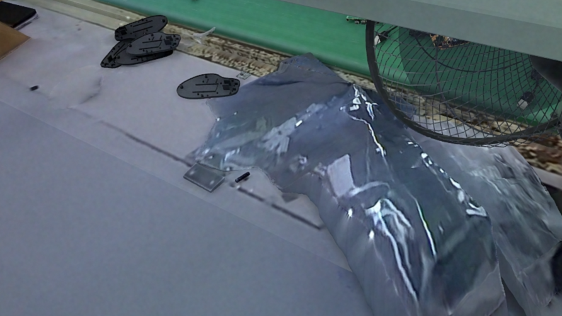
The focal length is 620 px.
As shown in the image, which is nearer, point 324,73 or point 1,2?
point 324,73

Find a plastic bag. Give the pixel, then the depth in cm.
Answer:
(392, 240), 70.4 cm

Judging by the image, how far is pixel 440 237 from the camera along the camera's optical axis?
2.296 feet

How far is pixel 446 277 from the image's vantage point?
66.2cm

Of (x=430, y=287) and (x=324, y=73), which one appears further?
(x=324, y=73)

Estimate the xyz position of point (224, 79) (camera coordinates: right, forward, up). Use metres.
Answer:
(-0.099, 1.084, 0.138)

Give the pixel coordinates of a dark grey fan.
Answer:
(447, 67)

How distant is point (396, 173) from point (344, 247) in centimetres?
12.0

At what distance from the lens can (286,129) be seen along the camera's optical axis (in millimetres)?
940

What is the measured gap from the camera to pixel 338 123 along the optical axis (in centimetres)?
91.8

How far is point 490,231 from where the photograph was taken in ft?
2.283

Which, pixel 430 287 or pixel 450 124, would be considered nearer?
pixel 430 287

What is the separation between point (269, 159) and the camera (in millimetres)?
904

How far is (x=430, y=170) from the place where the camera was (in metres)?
0.792

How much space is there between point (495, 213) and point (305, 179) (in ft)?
0.817

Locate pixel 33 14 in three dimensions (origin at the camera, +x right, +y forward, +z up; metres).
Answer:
(-0.561, 1.388, 0.325)

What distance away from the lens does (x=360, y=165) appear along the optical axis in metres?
0.822

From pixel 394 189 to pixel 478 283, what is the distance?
6.29 inches

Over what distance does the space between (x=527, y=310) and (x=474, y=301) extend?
0.204 ft
